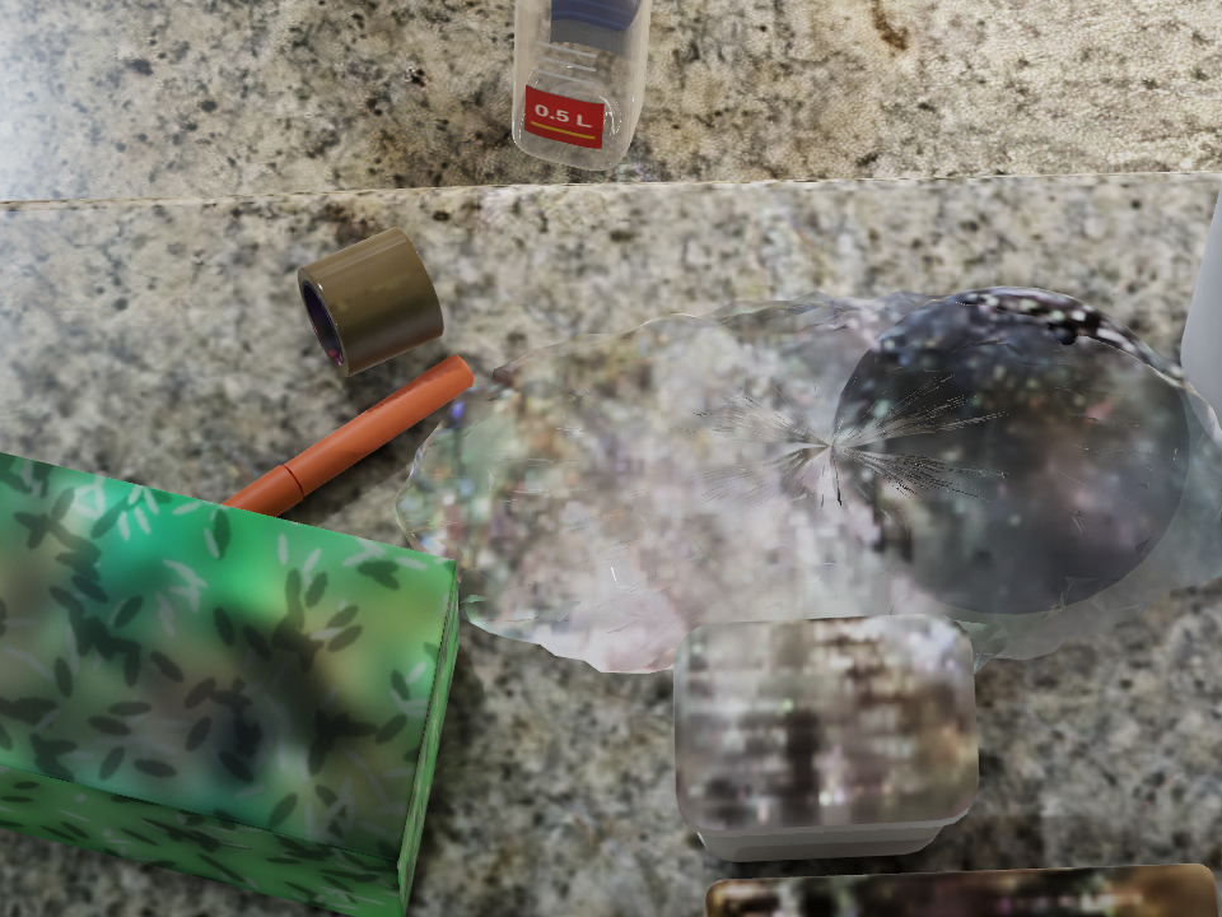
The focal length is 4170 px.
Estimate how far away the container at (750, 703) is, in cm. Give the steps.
Real size ≈ 12.8 cm
Opposite edges: (674, 744), (977, 731)
Apparent size = √((977 - 674)² + (744 - 731)²) = 303 px
Depth = focal length × real size / apparent size = 4170 × 12.8 / 303 = 176.2 cm
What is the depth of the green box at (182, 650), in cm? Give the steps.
Real size ≈ 15.6 cm
Opposite edges: (133, 860), (218, 504)
Apparent size = √((218 - 133)² + (860 - 504)²) = 366 px
Depth = focal length × real size / apparent size = 4170 × 15.6 / 366 = 177.7 cm
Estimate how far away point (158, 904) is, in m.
1.78
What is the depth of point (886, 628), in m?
1.78
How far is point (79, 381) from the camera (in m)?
1.90
